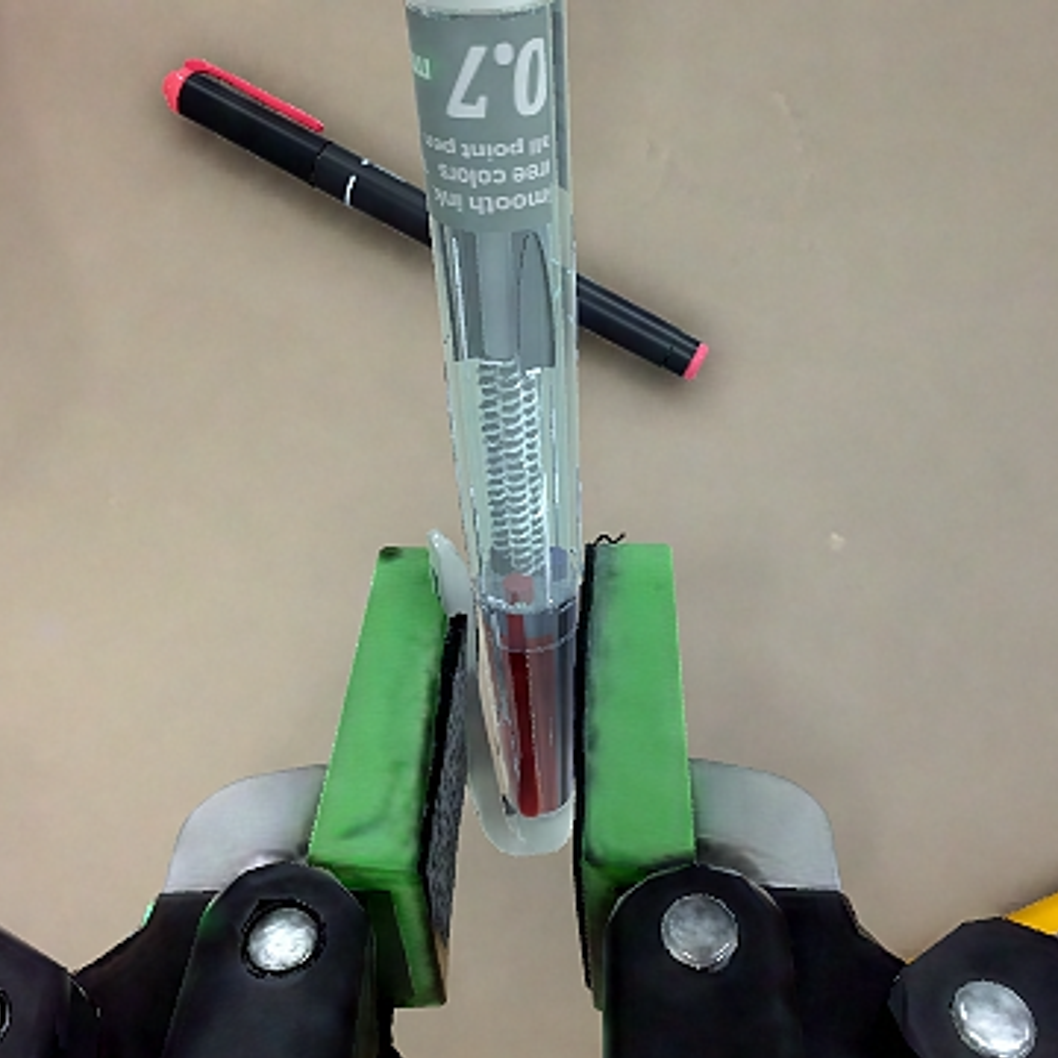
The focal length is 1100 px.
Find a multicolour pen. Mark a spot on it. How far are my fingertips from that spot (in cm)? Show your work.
Where the fingertips would meet: at (532, 633), depth ≈ 11.4 cm
Multicolour pen: at (501, 409), depth ≈ 8.6 cm
Forward = object depth - fingertip depth = 8.6 - 11.4 = -2.8 cm
Right of the fingertips ≈ -0.1 cm
Down from the fingertips ≈ -1.9 cm
Distance = √(forward² + right² + down²) = √((-2.8)² + (-0.1)² + (-1.9)²) = 3.4 cm
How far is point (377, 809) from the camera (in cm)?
8.3
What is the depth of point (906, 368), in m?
0.248
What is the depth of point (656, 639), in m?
0.096
